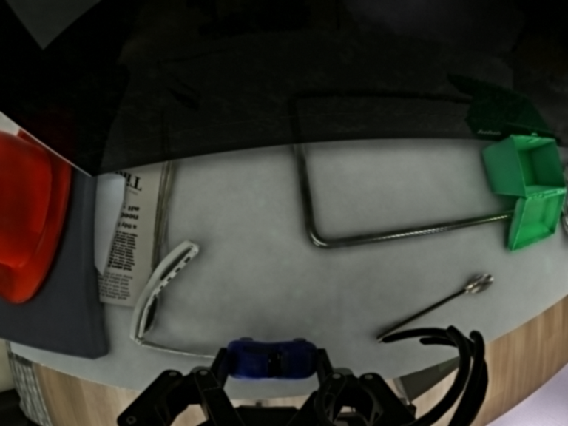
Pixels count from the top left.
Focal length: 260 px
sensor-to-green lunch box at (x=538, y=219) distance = 25.6 centimeters
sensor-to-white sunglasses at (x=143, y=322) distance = 19.2 centimeters
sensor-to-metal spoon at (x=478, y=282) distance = 23.5 centimeters
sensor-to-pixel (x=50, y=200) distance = 22.6 centimeters
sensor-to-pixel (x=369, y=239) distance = 24.7 centimeters
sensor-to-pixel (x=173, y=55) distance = 11.9 centimeters
